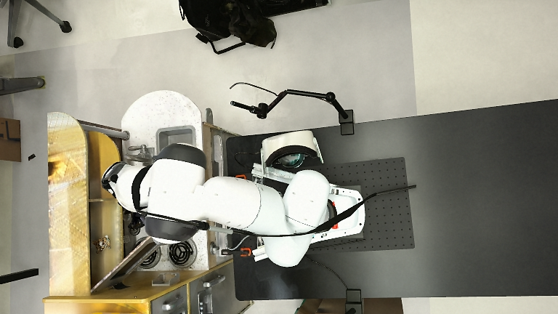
camera depth of the microwave door at pixel (111, 278) - 1.4 m.
farther target (the white vr headset at pixel (275, 145), the desk chair at pixel (17, 6)) - The desk chair.
depth at the black backpack at pixel (251, 34) - 2.2 m.
the surface at (445, 190) camera depth - 1.4 m.
